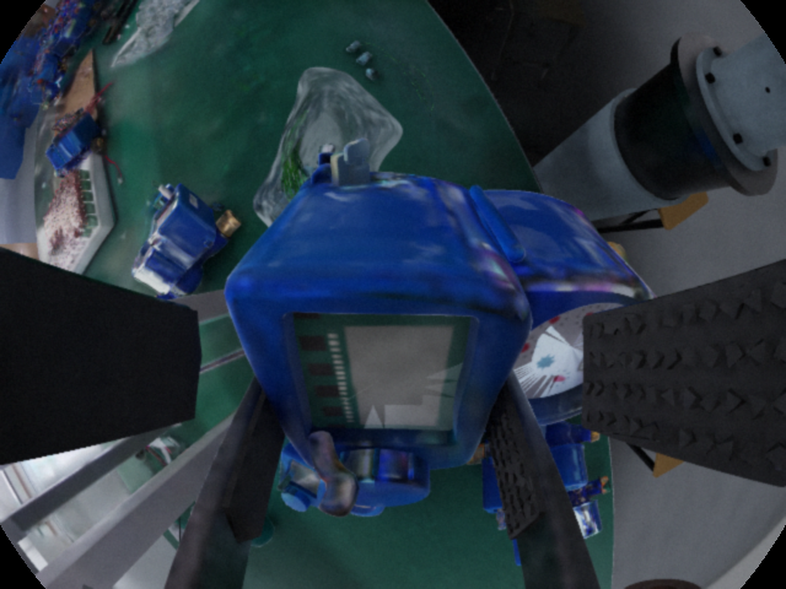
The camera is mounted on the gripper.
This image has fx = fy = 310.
Question: distance gripper fingertips→the blue water meter at [181, 270]?
[A] 548 millimetres [B] 276 millimetres [C] 196 millimetres [D] 389 millimetres
Answer: D

